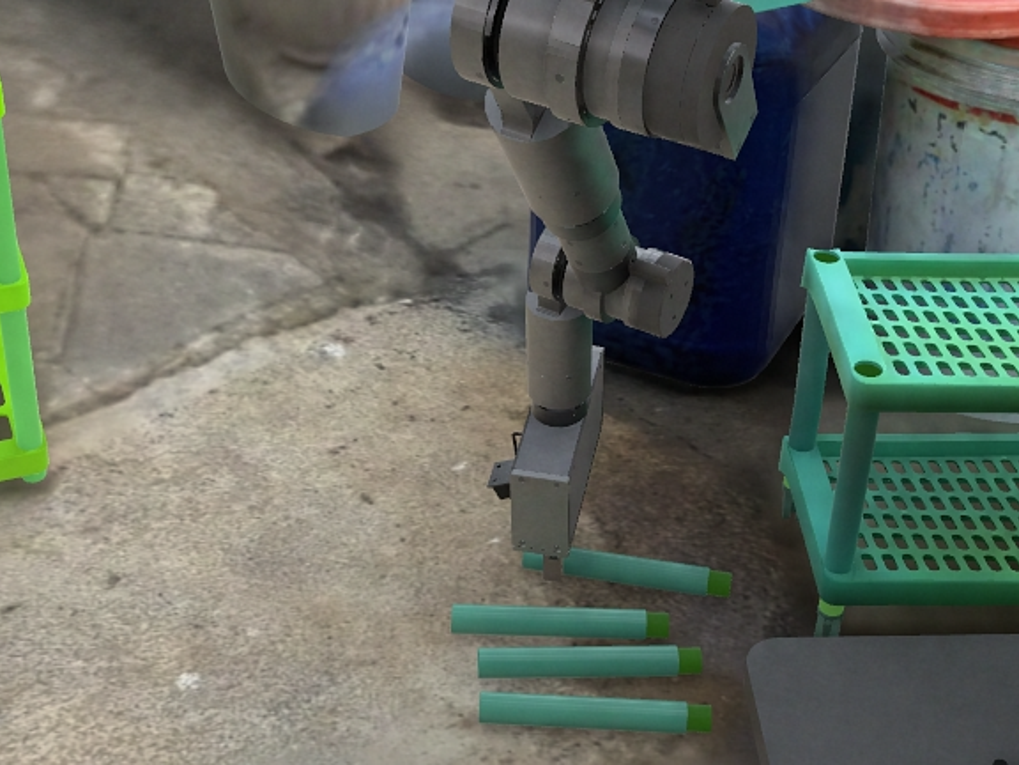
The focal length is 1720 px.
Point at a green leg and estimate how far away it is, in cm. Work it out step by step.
Location: (639, 622)
Opposite edges: (451, 618), (668, 625)
Apparent size = √((668 − 451)² + (625 − 618)²) = 217 px
Physical size ≈ 16.9 cm
Distance = focal length × physical size ÷ apparent size = 1720 × 16.9 ÷ 217 = 134.0 cm
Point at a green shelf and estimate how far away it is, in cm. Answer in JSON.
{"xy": [927, 394], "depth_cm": 121.7}
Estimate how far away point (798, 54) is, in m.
1.503
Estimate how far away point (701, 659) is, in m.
1.306
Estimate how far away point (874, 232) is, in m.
1.647
